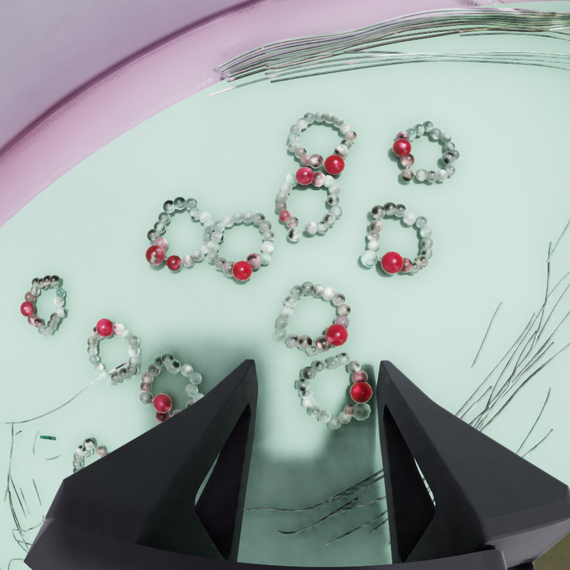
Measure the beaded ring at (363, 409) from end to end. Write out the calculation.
Physical size ≈ 2.4 cm
Endpoints: (302, 402), (366, 380)
Size in the image = √((366 − 302)² + (402 − 380)²) = 68 px
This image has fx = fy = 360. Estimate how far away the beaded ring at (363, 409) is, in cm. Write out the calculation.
Depth = focal length × physical size / size in the image = 360 × 2.4 / 68 = 12.7 cm
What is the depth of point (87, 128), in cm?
14.1
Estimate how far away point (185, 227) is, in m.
0.134
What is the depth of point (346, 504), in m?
0.121
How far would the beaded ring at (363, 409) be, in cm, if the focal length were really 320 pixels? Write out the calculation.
Depth = focal length × physical size / size in the image = 320 × 2.4 / 68 = 11.3 cm
